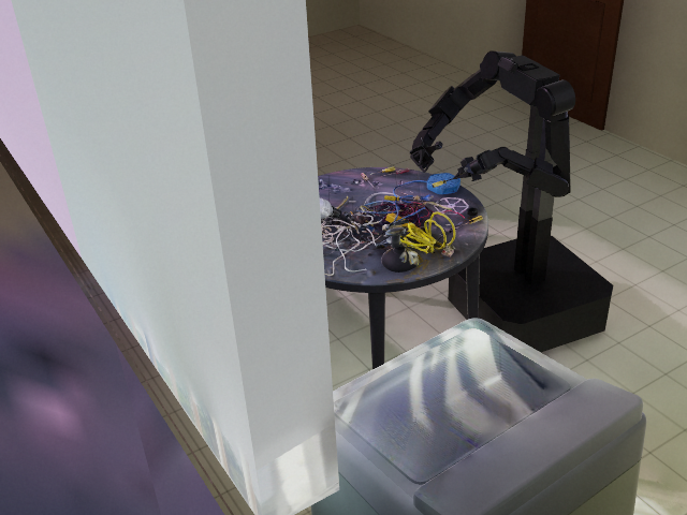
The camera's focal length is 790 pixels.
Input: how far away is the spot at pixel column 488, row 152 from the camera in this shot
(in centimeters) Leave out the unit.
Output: 321
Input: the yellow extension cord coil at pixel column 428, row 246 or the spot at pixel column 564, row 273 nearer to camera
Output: yellow extension cord coil at pixel column 428, row 246
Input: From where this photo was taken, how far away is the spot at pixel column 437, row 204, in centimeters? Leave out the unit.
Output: 342
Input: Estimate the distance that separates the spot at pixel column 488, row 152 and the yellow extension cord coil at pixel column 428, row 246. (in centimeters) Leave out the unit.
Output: 47
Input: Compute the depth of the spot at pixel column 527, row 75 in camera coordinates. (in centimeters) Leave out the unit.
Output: 312
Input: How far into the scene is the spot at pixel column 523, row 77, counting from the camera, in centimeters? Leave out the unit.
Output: 314
